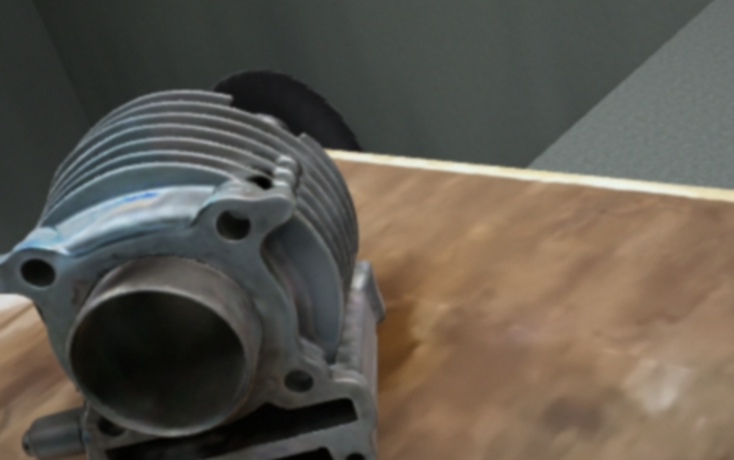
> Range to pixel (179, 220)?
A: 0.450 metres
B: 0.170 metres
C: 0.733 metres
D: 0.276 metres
D: 0.276 metres
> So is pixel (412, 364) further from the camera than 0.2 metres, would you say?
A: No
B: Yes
B: Yes
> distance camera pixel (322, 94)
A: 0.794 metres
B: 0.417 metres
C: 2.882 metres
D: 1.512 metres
D: 1.512 metres
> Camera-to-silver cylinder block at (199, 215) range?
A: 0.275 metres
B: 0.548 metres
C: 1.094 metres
A: 0.275 metres
